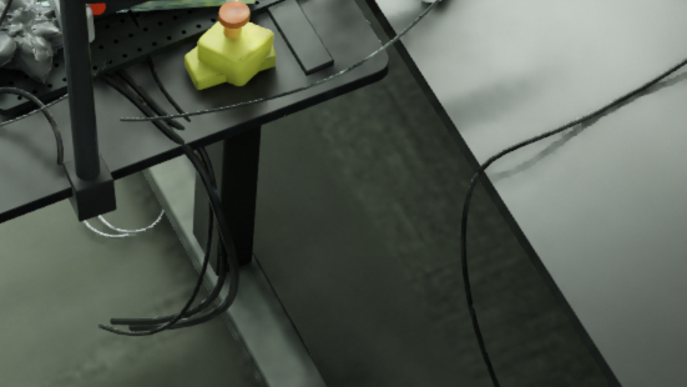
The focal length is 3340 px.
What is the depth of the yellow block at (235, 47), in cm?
418.5
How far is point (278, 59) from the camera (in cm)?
423.8
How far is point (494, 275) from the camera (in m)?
4.946
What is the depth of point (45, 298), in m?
4.957
